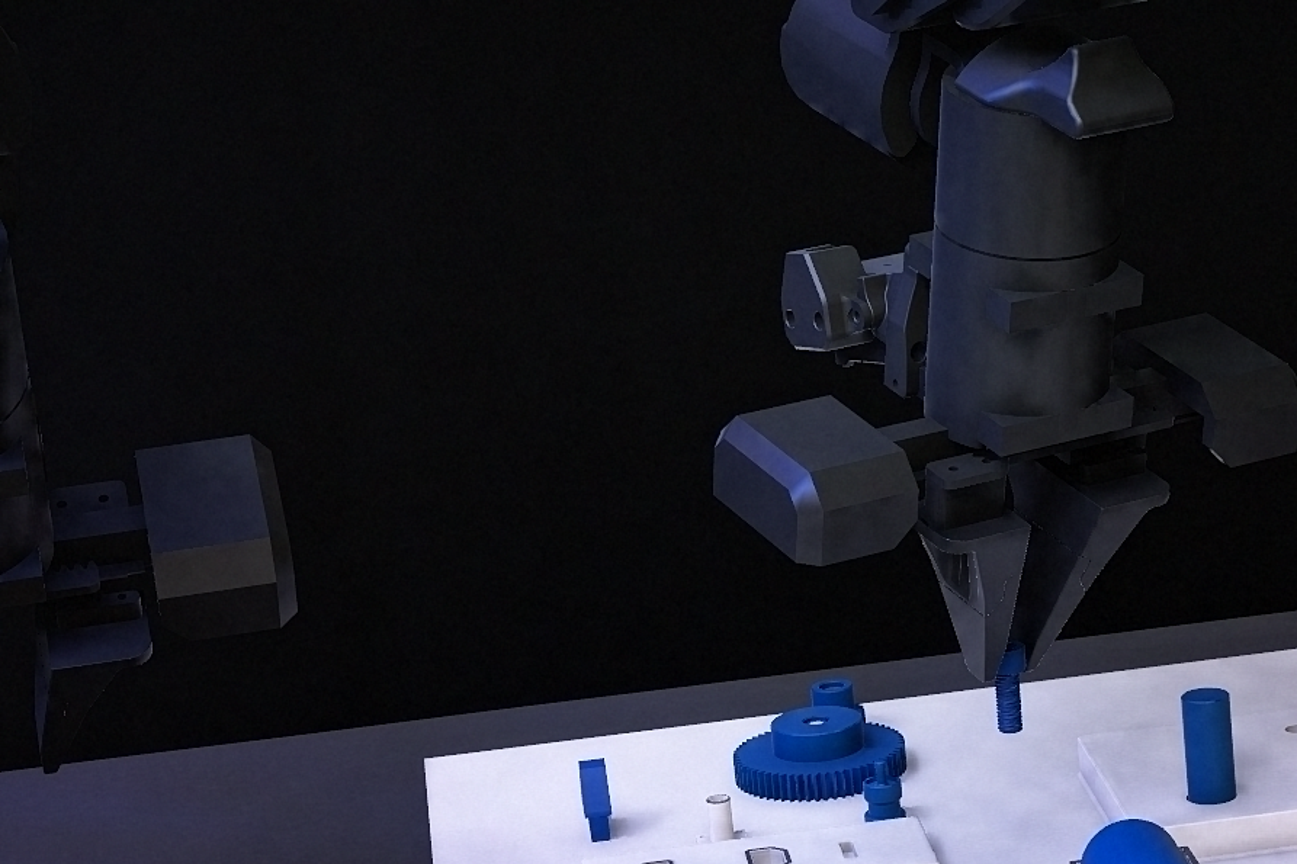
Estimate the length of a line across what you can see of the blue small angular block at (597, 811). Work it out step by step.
Actual size: about 2.9 cm
Opposite edges: (590, 759), (601, 840)
Size in the image = sqrt((601 - 590)^2 + (840 - 759)^2) = 82 px
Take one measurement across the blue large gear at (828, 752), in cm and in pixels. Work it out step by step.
Actual size: about 6.2 cm
Opposite edges: (733, 758), (904, 749)
Size in the image = sqrt((904 - 733)^2 + (758 - 749)^2) = 171 px
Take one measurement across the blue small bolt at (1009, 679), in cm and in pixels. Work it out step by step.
Actual size: about 3.0 cm
Opposite edges: (1007, 733), (1011, 640)
Size in the image = sqrt((1011 - 1007)^2 + (733 - 640)^2) = 93 px
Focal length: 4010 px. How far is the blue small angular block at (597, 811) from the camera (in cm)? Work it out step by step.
Depth = focal length * actual size / size in the image = 4010 * 2.9 / 82 = 141.8 cm
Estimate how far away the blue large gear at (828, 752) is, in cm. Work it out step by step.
Depth = focal length * actual size / size in the image = 4010 * 6.2 / 171 = 145.4 cm
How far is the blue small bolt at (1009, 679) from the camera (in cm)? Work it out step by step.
Depth = focal length * actual size / size in the image = 4010 * 3.0 / 93 = 129.4 cm
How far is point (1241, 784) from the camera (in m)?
1.354
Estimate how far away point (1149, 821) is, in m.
1.328
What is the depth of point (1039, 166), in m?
1.181
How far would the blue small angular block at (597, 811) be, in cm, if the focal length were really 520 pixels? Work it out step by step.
Depth = focal length * actual size / size in the image = 520 * 2.9 / 82 = 18.4 cm
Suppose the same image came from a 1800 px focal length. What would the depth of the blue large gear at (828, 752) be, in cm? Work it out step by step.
Depth = focal length * actual size / size in the image = 1800 * 6.2 / 171 = 65.3 cm
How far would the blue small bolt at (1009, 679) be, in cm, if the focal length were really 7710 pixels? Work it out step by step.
Depth = focal length * actual size / size in the image = 7710 * 3.0 / 93 = 248.7 cm
